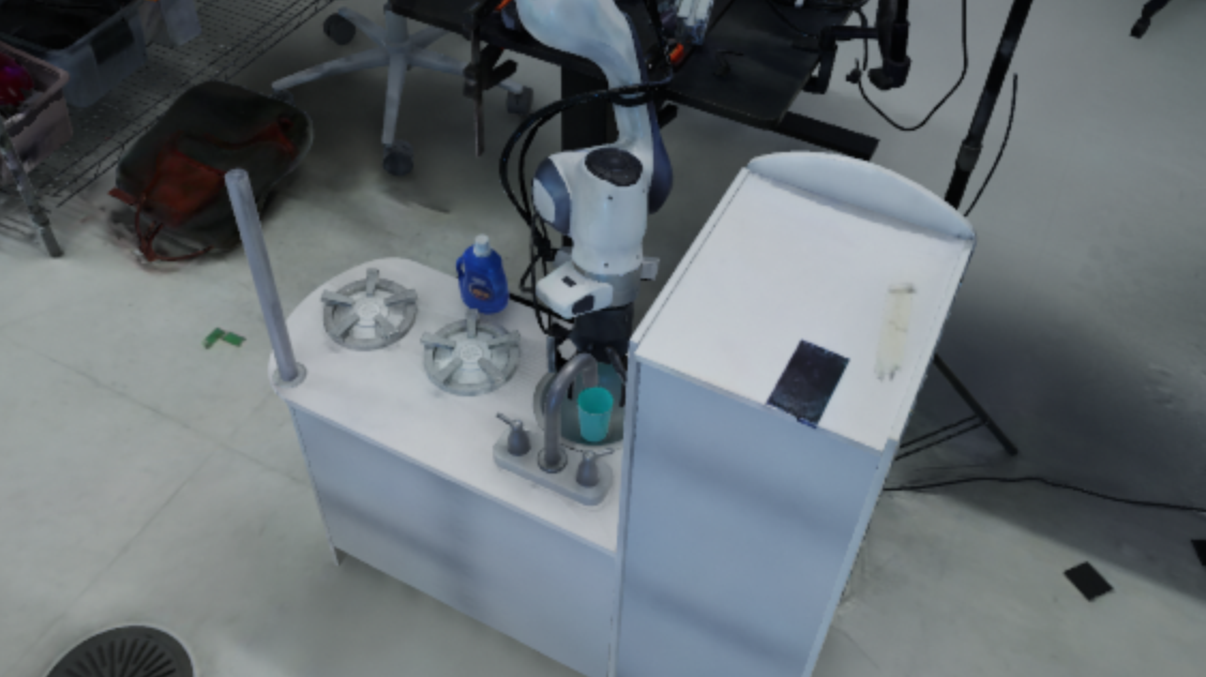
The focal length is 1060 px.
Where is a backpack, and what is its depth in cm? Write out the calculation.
Position in the image: (206, 148)
Edges: (140, 252), (260, 94)
Apparent size = √((260 - 140)² + (252 - 94)²) = 198 px
True size ≈ 43.0 cm
Depth = focal length · true size / apparent size = 1060 · 43.0 / 198 = 230.2 cm
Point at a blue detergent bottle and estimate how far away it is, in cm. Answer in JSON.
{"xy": [474, 286], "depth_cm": 149.5}
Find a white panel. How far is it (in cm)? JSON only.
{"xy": [815, 170], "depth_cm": 113.2}
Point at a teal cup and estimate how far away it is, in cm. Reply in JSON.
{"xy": [598, 429], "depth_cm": 143.3}
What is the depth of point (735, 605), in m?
1.242
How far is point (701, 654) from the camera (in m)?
1.362
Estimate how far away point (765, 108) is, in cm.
137.2
